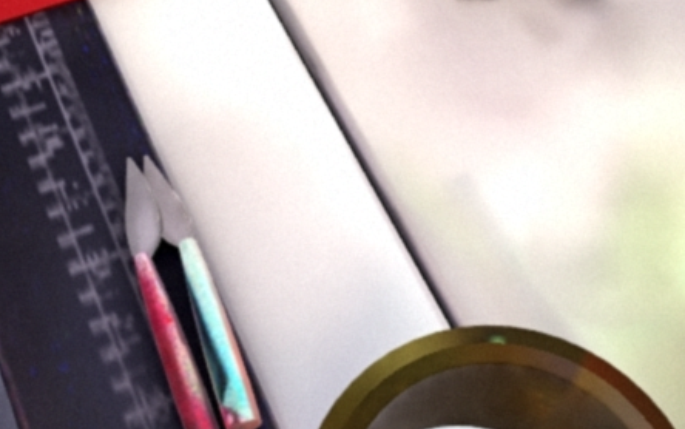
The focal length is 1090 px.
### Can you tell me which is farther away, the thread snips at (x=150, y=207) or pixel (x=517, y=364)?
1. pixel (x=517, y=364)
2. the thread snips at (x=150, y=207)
2.

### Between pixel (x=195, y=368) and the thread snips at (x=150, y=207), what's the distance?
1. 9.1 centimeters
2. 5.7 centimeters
2.

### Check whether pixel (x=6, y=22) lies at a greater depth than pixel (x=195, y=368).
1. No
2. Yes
2.

